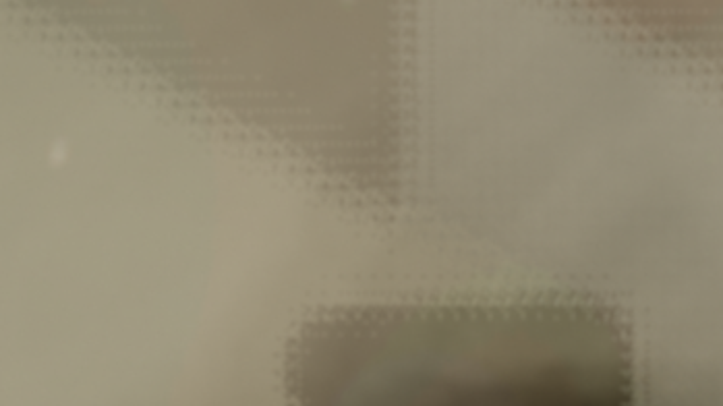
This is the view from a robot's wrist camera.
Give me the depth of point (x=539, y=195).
about 107 mm
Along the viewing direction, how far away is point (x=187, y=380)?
about 106 mm
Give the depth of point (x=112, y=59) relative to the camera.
about 109 mm
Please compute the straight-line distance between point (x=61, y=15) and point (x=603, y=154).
about 35 mm
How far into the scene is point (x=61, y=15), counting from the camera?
about 110 mm
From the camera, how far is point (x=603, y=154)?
about 108 mm
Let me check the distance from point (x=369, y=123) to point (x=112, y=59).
about 17 mm
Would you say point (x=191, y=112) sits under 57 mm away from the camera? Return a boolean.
false
